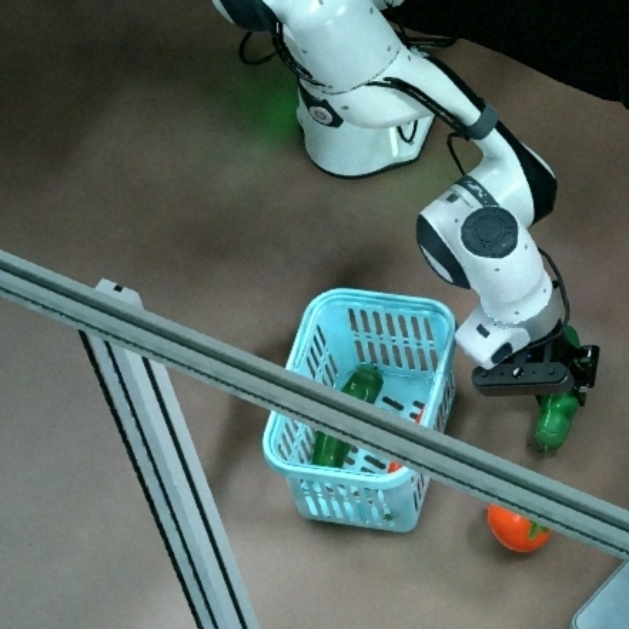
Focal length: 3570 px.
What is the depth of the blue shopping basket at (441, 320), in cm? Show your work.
Actual size ≈ 20.8 cm
Opposite edges: (301, 320), (453, 371)
Size in the image = sqrt((453 - 301)^2 + (371 - 320)^2) = 160 px
Depth = focal length * actual size / size in the image = 3570 * 20.8 / 160 = 464.1 cm
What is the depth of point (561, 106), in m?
4.778
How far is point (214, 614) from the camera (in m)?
3.646
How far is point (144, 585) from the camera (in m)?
4.463
